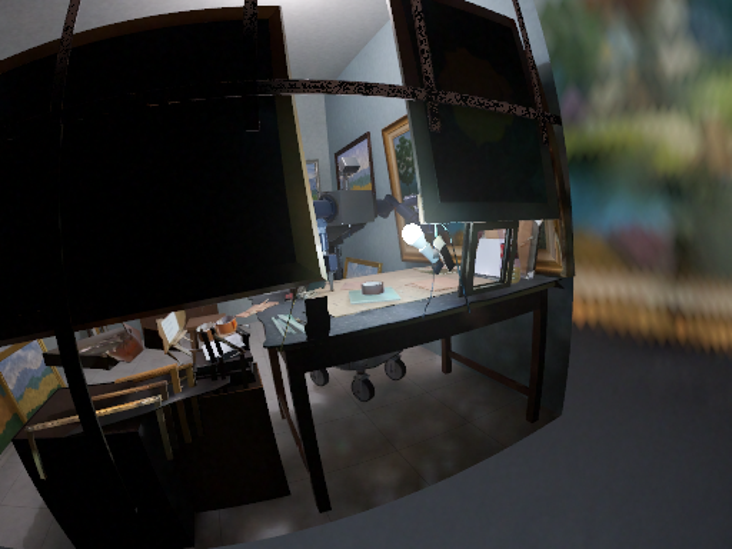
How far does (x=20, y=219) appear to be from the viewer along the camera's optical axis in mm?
631

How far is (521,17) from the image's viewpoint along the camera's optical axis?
121.5 centimetres

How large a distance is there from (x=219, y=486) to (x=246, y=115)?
1.363m

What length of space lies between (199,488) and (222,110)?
1.379 m

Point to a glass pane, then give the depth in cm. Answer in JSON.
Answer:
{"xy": [386, 296], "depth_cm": 138.8}

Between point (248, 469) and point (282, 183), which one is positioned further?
point (248, 469)

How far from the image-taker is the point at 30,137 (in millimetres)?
615

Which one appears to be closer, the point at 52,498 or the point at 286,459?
the point at 52,498

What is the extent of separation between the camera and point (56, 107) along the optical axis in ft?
2.061

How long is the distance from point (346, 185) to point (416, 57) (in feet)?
3.454

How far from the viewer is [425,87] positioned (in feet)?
3.481

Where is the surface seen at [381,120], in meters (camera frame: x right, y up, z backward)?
(0.137, 1.407, -2.956)

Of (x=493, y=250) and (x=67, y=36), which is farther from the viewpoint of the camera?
(x=493, y=250)

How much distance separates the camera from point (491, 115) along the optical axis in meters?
1.210

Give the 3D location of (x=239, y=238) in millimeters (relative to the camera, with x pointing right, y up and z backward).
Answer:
(-346, 100, -902)

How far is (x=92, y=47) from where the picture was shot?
654 mm

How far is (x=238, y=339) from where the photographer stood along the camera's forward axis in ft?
4.158

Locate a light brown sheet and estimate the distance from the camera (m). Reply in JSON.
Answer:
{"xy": [445, 283], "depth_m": 1.562}

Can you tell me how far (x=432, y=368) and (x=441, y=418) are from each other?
2.255 ft
